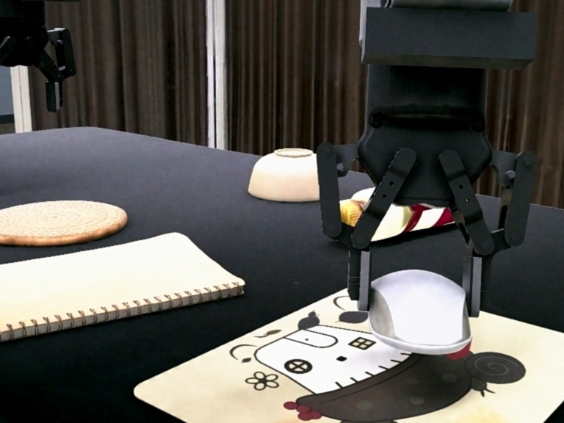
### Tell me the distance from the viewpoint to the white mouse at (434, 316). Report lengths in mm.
425 mm

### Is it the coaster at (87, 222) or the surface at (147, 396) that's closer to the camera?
the surface at (147, 396)

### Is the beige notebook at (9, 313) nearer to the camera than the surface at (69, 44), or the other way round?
the beige notebook at (9, 313)

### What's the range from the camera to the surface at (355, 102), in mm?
1626 mm

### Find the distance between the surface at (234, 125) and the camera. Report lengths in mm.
1832 mm

